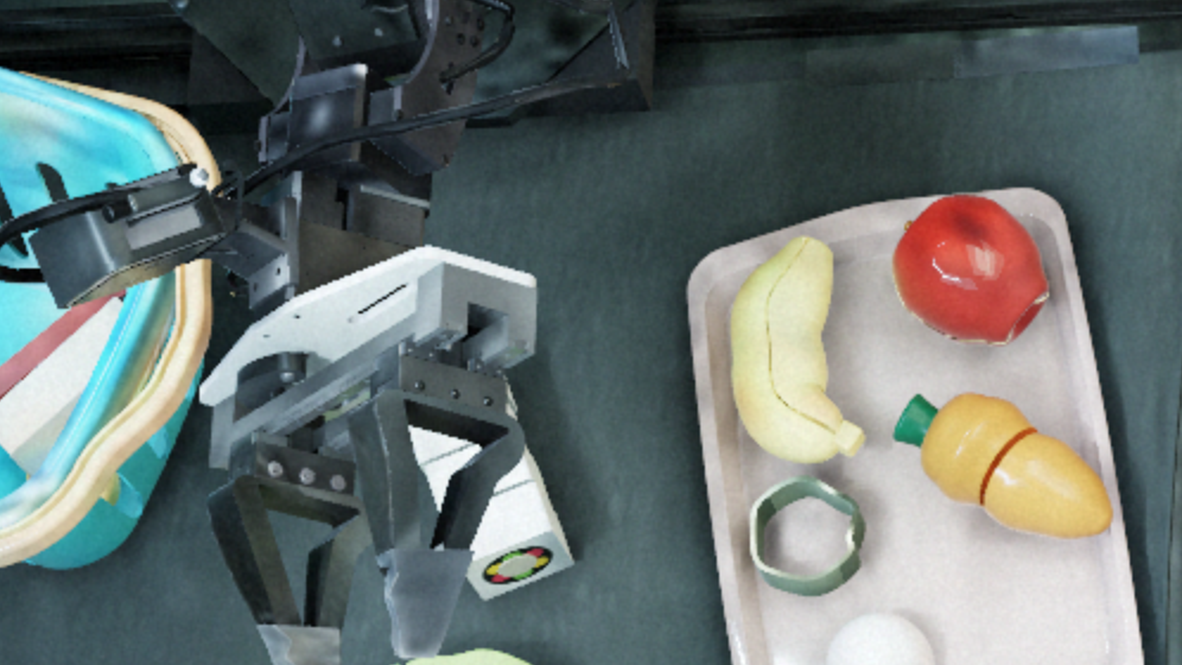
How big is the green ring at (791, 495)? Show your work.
Physical size ≈ 4.5 cm
Edges: (808, 475), (808, 595)
Apparent size = 595 − 475 = 120 px
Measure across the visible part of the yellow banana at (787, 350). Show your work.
Physical size ≈ 8.3 cm
Edges: (771, 256), (806, 462)
Apparent size = √((806 − 771)² + (462 − 256)²) = 209 px
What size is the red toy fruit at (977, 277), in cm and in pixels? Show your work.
Physical size ≈ 5.3 cm
Edges: (914, 221), (1020, 315)
Apparent size = √((1020 − 914)² + (315 − 221)²) = 142 px
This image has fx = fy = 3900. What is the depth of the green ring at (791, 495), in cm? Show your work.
Distance from the camera = focal length × physical size ÷ apparent size = 3900 × 4.5 ÷ 120 = 146.2 cm
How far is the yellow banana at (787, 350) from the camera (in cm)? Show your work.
Distance from the camera = focal length × physical size ÷ apparent size = 3900 × 8.3 ÷ 209 = 154.9 cm
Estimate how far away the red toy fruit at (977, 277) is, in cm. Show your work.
Distance from the camera = focal length × physical size ÷ apparent size = 3900 × 5.3 ÷ 142 = 145.6 cm
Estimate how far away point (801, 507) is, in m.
1.482
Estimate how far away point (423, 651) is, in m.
1.197
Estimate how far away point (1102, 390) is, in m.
1.477
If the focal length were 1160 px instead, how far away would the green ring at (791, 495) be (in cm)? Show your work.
Distance from the camera = focal length × physical size ÷ apparent size = 1160 × 4.5 ÷ 120 = 43.5 cm
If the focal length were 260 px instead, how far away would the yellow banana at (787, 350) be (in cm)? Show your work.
Distance from the camera = focal length × physical size ÷ apparent size = 260 × 8.3 ÷ 209 = 10.3 cm
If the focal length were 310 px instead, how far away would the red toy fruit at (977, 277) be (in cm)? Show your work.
Distance from the camera = focal length × physical size ÷ apparent size = 310 × 5.3 ÷ 142 = 11.6 cm
